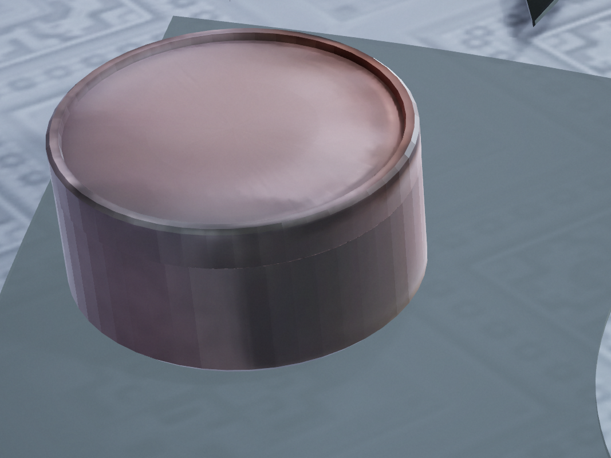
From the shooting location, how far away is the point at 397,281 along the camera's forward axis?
610mm

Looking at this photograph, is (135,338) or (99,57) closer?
(135,338)

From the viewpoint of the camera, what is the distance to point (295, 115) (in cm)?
61.8

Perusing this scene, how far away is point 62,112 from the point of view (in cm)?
62.0

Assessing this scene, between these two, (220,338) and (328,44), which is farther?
(328,44)

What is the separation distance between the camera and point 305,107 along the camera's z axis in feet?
2.037

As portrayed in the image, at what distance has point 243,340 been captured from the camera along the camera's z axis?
59.5 centimetres

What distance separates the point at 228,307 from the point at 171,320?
0.048ft

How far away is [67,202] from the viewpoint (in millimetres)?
598

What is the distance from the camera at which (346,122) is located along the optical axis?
61.5cm

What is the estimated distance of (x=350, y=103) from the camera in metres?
0.622

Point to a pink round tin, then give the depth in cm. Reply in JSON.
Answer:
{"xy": [250, 327], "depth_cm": 59.3}

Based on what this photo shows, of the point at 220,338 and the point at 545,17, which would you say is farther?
the point at 545,17

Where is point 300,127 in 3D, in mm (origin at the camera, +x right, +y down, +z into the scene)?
(-1, -24, 614)

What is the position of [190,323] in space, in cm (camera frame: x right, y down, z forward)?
(-2.6, 2.1, 59.4)

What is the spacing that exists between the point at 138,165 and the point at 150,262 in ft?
0.091

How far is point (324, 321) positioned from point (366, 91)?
0.203ft

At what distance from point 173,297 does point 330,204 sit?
4.1cm
